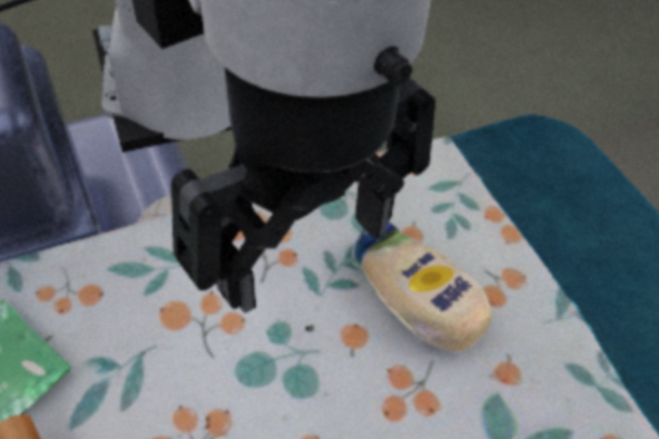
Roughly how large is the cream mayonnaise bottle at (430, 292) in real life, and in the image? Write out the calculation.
Actual size ≈ 12.2 cm
Opposite edges: (379, 241), (478, 340)
Size in the image = √((478 − 379)² + (340 − 241)²) = 140 px
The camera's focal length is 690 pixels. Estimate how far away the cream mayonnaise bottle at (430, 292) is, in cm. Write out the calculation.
Depth = focal length × actual size ÷ size in the image = 690 × 12.2 ÷ 140 = 60.1 cm
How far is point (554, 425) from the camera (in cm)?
55.9
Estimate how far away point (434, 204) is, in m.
0.700
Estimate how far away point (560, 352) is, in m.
0.600
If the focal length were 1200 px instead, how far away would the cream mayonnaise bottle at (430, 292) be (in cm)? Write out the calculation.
Depth = focal length × actual size ÷ size in the image = 1200 × 12.2 ÷ 140 = 104.6 cm
